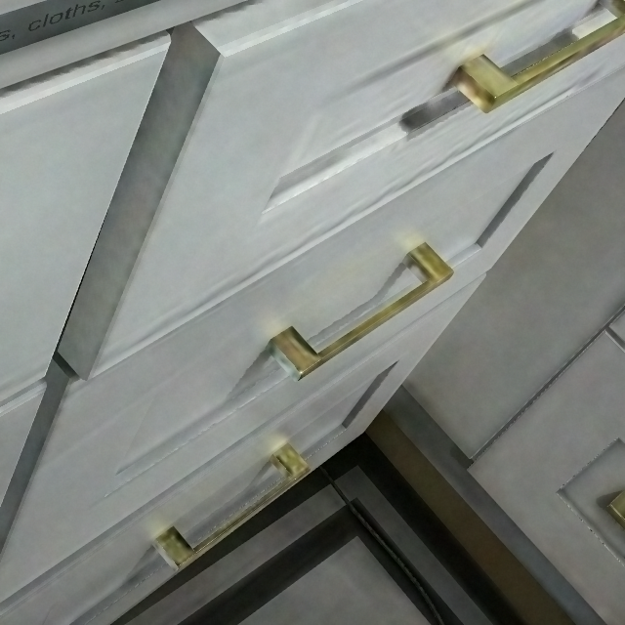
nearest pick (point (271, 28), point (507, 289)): point (271, 28)
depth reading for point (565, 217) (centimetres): 105.1
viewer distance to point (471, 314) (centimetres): 117.9
